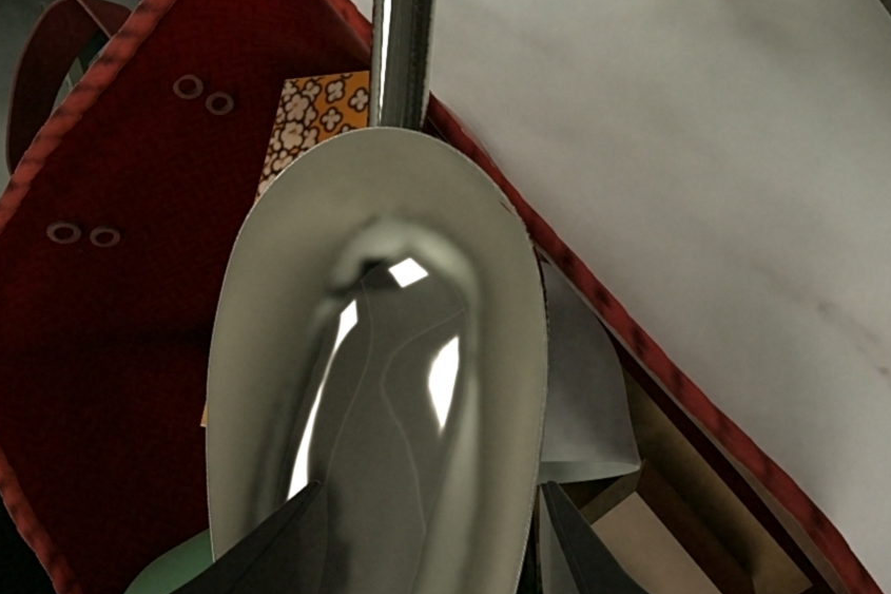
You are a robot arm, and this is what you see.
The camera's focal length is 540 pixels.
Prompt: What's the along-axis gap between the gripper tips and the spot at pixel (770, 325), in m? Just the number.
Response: 0.183

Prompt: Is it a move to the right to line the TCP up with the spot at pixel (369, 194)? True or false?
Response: false

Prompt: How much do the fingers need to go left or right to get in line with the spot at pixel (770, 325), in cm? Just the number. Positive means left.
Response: -15.6

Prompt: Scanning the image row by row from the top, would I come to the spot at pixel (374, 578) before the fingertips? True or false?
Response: false

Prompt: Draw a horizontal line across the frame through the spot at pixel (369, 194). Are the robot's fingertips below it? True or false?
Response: true

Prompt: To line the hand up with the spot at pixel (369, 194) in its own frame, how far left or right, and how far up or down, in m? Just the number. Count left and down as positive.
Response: [0.028, -0.065]

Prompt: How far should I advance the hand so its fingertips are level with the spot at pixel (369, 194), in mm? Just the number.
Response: 88

